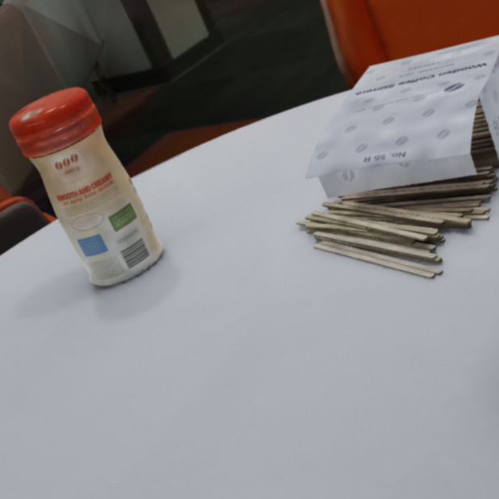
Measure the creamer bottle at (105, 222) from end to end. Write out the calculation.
Real span ≈ 13.5 cm
Opposite edges: (68, 146), (132, 276)
Span in the image = √((132 − 68)² + (276 − 146)²) = 145 px
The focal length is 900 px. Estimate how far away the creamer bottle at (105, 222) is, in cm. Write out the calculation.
Distance = focal length × real span ÷ span in the image = 900 × 13.5 ÷ 145 = 83.8 cm
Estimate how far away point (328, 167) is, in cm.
74.3
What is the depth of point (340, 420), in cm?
53.9
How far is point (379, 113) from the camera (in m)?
0.776
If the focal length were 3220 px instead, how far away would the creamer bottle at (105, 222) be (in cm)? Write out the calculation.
Distance = focal length × real span ÷ span in the image = 3220 × 13.5 ÷ 145 = 299.8 cm
